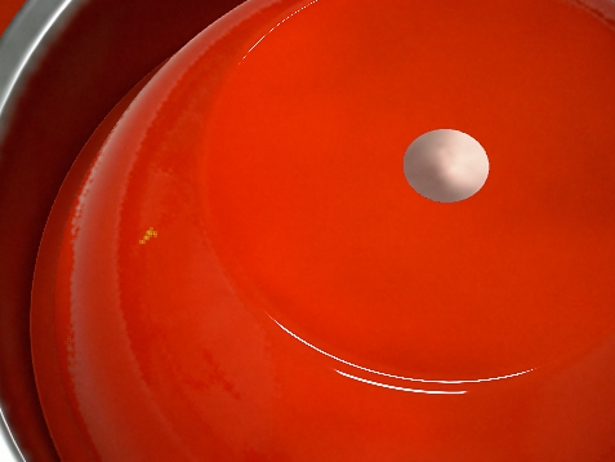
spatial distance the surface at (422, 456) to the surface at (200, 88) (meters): 0.085
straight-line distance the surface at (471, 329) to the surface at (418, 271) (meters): 0.015
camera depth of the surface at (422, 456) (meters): 0.504
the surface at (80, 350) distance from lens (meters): 0.546
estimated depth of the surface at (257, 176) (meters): 0.523
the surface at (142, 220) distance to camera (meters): 0.530
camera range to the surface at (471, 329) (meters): 0.507
